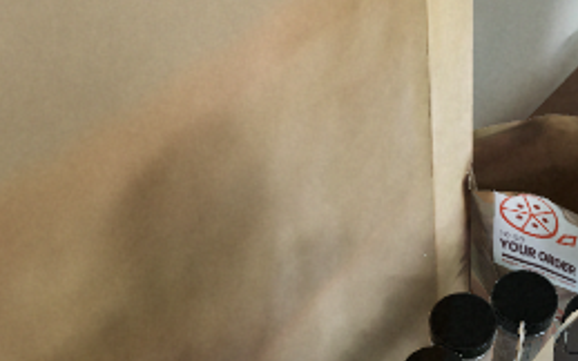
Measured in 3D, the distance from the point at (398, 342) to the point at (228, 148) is 341 millimetres.
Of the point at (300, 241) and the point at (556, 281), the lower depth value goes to the point at (300, 241).
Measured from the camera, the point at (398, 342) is 900 millimetres away.
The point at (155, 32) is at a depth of 523 millimetres.
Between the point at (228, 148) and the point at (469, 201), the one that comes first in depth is the point at (228, 148).
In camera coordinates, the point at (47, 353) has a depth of 577 millimetres.
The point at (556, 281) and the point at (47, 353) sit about 416 millimetres from each other.
